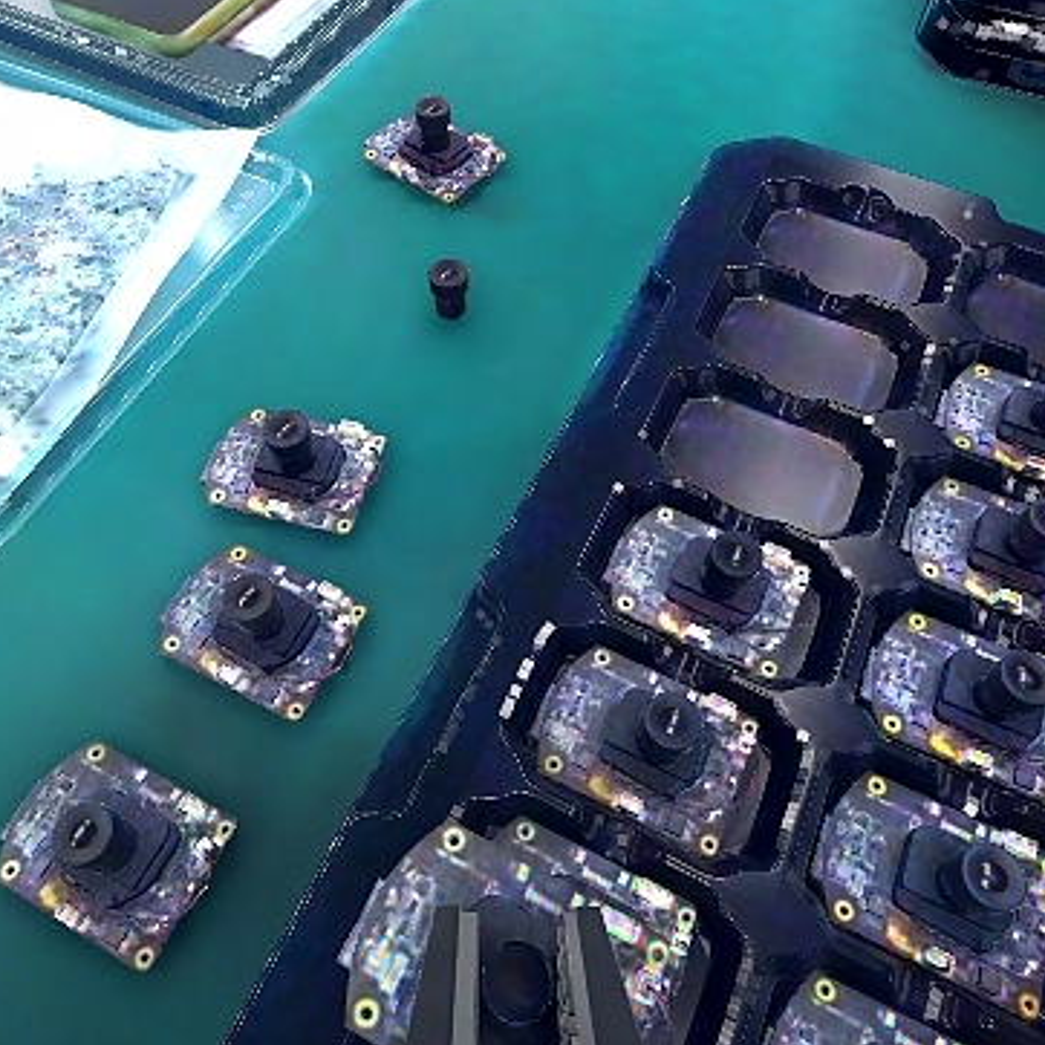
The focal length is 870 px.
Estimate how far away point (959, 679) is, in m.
0.236
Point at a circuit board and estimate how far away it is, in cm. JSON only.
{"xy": [685, 737], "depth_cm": 20.9}
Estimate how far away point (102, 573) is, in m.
0.271
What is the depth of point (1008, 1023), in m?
0.195
